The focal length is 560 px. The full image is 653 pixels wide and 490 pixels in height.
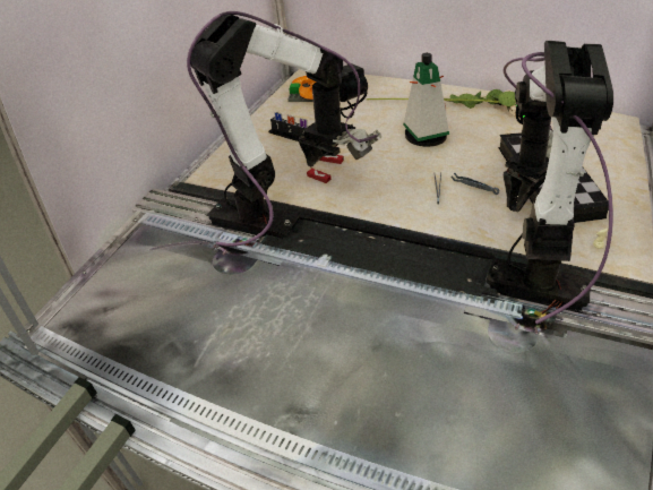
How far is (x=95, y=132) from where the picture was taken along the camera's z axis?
1.128m

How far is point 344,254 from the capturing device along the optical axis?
3.661 ft

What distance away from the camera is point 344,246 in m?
1.133

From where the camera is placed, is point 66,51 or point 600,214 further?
point 600,214

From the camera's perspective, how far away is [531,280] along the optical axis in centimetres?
98.5

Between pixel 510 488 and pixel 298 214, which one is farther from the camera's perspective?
pixel 298 214

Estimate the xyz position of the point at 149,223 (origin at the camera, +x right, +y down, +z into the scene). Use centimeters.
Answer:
(-40.4, -4.8, 124.6)

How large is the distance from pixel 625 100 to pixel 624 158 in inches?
10.43

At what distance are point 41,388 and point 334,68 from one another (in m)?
0.840

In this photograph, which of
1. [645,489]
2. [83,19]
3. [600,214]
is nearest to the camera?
[645,489]

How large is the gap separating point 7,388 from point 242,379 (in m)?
1.386

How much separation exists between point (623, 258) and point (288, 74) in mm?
1240

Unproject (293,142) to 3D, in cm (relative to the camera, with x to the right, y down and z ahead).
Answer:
(-8.5, -27.2, 147.2)

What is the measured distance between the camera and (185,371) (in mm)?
935

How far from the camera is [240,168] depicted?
1108 millimetres

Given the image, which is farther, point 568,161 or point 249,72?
point 249,72

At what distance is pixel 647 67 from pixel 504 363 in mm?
1036

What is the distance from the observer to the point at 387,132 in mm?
1475

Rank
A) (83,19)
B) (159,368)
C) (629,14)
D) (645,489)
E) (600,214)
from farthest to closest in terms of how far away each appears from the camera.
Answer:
(629,14), (600,214), (83,19), (159,368), (645,489)

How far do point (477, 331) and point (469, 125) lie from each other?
71.2cm

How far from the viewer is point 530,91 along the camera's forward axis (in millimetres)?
974

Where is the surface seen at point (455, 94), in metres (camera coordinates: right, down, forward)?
(0.393, -0.444, 1.621)

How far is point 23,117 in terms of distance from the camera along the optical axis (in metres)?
0.932
